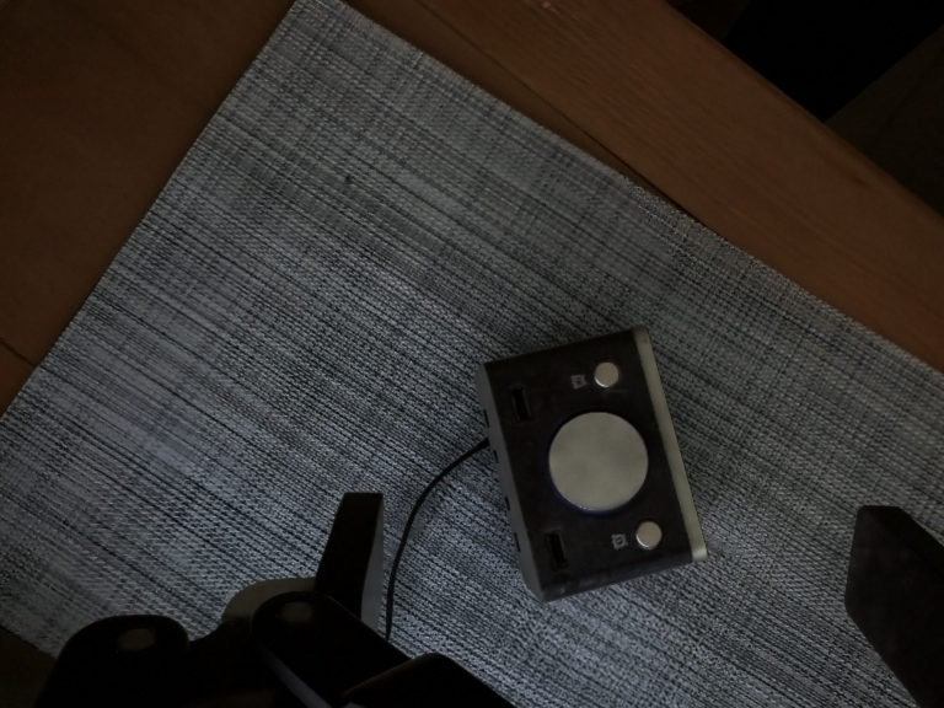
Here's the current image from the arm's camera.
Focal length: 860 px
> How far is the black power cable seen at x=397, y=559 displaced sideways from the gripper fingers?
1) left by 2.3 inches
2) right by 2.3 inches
1
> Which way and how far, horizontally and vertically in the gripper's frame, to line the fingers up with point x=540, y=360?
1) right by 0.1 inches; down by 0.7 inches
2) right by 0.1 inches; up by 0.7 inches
1
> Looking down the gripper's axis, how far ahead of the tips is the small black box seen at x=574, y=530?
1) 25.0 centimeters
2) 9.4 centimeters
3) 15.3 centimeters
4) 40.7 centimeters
3
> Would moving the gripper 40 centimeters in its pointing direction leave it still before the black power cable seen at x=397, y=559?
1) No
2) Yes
1
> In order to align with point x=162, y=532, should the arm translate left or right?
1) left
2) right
1
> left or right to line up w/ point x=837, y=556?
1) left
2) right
2
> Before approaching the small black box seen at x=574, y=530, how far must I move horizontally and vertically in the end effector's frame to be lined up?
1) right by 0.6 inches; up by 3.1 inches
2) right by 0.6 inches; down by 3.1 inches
2
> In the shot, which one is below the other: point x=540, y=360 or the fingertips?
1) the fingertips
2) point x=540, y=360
1
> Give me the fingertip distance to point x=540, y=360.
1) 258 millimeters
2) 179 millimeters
2
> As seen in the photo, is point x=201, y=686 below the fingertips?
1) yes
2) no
1
